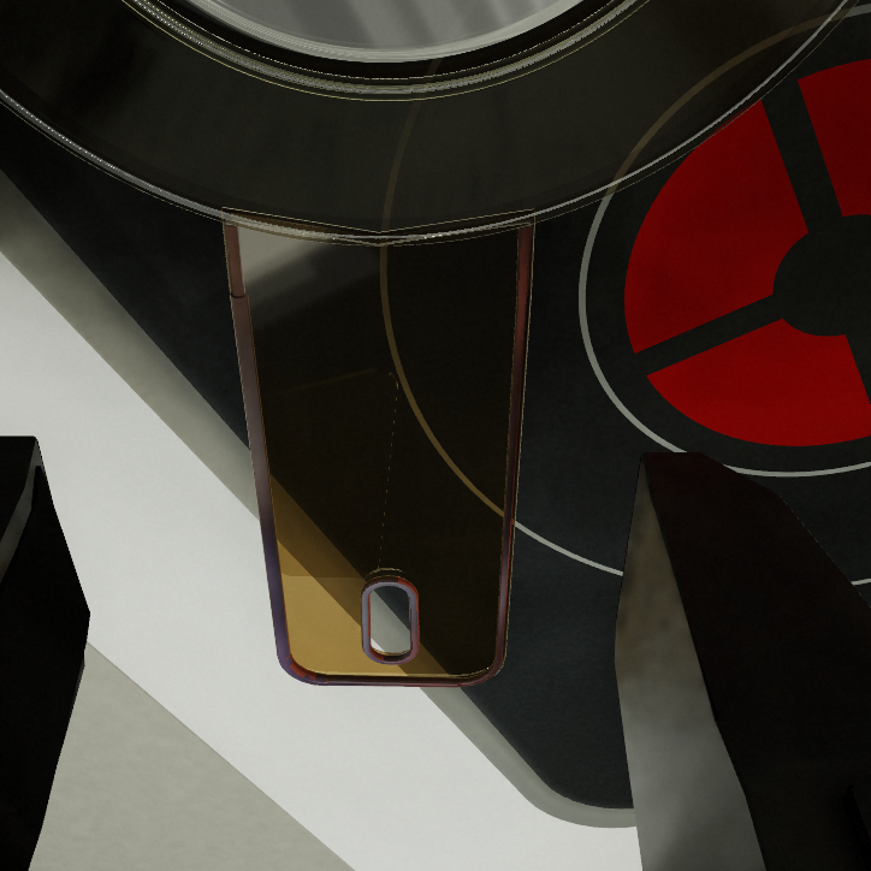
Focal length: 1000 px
> I need to center on pixel column 261, row 474. Shift left or right?
Easy: left.
> What is the depth gap between the gripper fingertips and pixel column 142, row 373, along the approach direction only? I need it in inches.
1.4 in in the pointing direction.
> What's the sideways correction so the jaws line up with pixel column 572, row 590? I need it in inches.
1.2 in to the right, roughly.
> Tell me which way, left or right, the TCP should go for pixel column 142, row 373.
Left, as far as I can tell.
